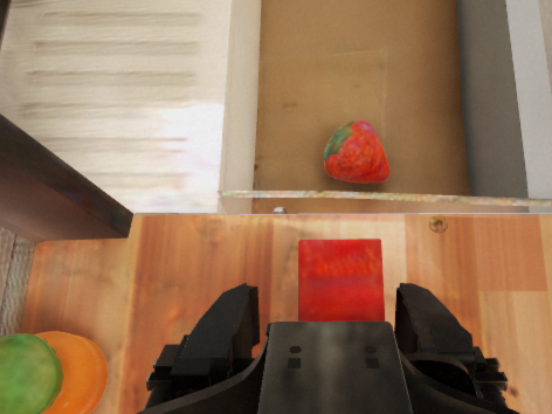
[INFO] the spot at 525,69 alignment move from the gripper's centerline (cm; count left and down as positive): (-11, -7)
[INFO] the red strawberry horizontal offset from tool tip (cm; use signs: + is left): -3
[INFO] hand lateral shift for the spot at 163,245 (cm; positive means left): 7
[INFO] fingertip approach distance the spot at 163,245 (cm): 6
